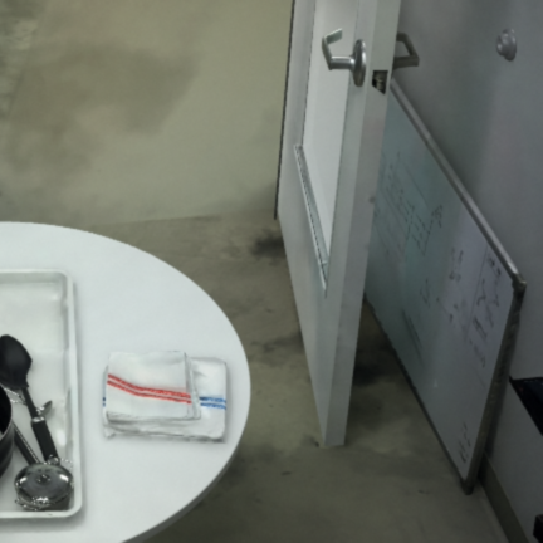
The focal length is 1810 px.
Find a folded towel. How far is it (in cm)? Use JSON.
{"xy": [147, 395], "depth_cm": 310.5}
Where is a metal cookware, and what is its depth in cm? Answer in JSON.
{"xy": [52, 475], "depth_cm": 293.5}
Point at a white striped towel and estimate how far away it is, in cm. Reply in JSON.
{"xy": [211, 427], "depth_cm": 306.1}
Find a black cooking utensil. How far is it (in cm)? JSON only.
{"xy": [10, 370], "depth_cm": 319.9}
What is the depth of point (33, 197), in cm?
483.2
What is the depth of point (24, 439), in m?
3.040
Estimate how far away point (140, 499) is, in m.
2.959
